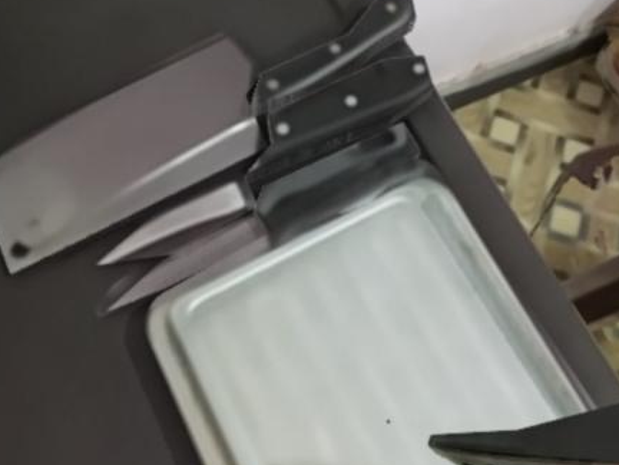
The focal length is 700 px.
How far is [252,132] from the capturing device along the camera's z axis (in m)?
0.375

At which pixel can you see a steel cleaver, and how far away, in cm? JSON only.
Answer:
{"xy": [98, 142], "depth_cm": 36.5}

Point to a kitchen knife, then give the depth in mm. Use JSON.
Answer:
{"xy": [295, 193], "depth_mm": 352}

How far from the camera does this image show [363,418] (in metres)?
0.324

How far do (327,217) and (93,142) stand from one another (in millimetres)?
129

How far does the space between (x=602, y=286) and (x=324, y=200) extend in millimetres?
492

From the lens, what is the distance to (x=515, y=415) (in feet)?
1.085

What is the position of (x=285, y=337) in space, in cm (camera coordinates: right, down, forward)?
(-1.1, 5.0, 33.6)

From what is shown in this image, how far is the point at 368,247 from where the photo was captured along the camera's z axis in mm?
356

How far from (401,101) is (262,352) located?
0.153 meters

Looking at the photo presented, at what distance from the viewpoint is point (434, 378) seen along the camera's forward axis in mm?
334

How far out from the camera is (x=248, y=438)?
317mm

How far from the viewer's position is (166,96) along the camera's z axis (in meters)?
0.379

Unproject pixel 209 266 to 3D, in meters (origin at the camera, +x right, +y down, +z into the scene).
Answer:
(-0.049, 0.017, 0.346)

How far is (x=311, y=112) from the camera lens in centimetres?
37.0
